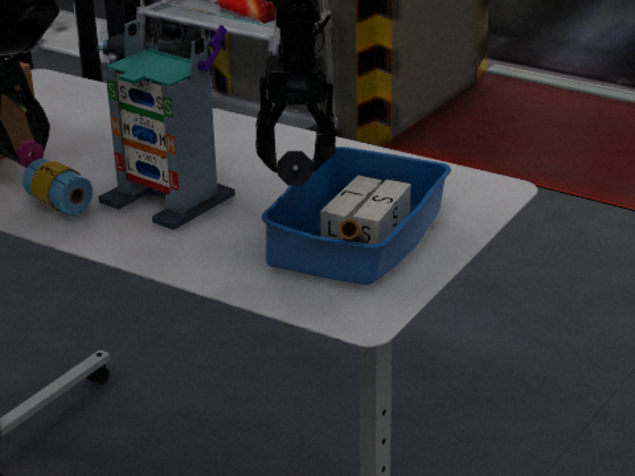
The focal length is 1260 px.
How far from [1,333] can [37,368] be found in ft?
0.675

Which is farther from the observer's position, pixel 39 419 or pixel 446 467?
pixel 39 419

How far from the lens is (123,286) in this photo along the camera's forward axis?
3485mm

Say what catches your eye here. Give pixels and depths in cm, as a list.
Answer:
- black end cap [291, 175]: 175.5 cm
- apron roll [80, 196]: 213.3 cm
- core [345, 230]: 189.0 cm
- dispenser box [180, 99]: 202.5 cm

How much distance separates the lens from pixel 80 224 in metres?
2.114

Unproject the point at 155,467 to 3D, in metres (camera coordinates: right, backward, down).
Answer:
(-0.359, -2.781, 0.508)

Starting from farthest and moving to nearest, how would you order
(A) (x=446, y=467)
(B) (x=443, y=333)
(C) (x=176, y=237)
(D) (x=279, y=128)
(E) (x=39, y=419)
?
(B) (x=443, y=333), (E) (x=39, y=419), (A) (x=446, y=467), (D) (x=279, y=128), (C) (x=176, y=237)

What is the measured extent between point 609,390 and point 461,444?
1.388ft

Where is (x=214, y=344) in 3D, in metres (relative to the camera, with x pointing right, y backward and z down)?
(-0.262, -3.216, 0.273)

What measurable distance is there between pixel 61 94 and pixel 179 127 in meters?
0.668

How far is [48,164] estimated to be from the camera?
2145 millimetres

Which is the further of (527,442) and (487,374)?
(487,374)

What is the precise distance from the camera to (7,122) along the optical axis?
2.332 m

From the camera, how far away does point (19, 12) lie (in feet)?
4.739

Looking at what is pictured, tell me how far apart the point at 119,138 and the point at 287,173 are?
1.580 feet

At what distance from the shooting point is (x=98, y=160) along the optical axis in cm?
233.3

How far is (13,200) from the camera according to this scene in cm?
219.6

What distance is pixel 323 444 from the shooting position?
2.841 meters
